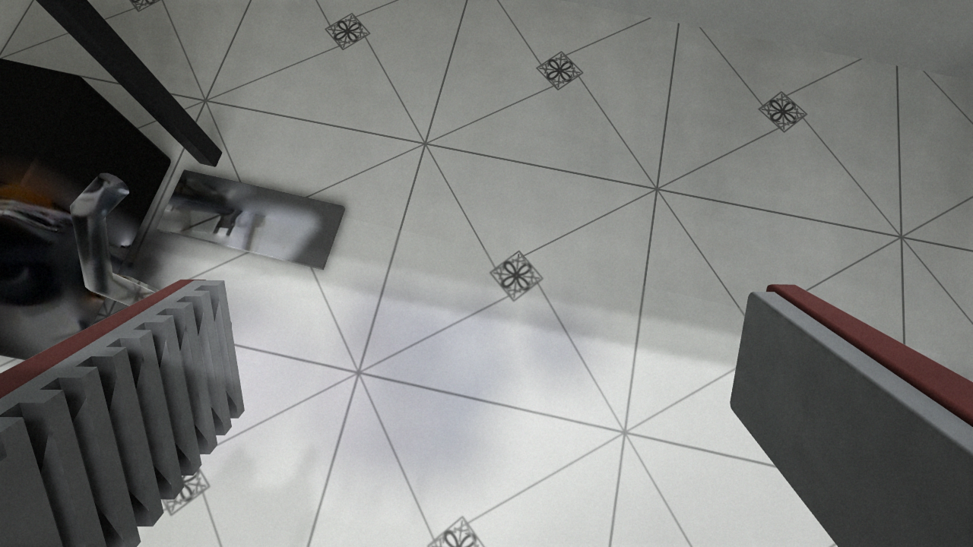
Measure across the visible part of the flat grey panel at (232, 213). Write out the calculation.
True size ≈ 33.3 cm
Endpoints: (169, 199), (335, 238)
Size in the image = √((335 - 169)² + (238 - 199)²) = 171 px
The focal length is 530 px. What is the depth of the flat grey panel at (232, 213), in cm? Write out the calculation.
Depth = focal length × true size / size in the image = 530 × 33.3 / 171 = 103.2 cm
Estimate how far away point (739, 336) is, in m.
0.953
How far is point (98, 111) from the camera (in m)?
0.857
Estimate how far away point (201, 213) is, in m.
1.006
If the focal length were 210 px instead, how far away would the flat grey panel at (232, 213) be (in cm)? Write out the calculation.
Depth = focal length × true size / size in the image = 210 × 33.3 / 171 = 40.9 cm
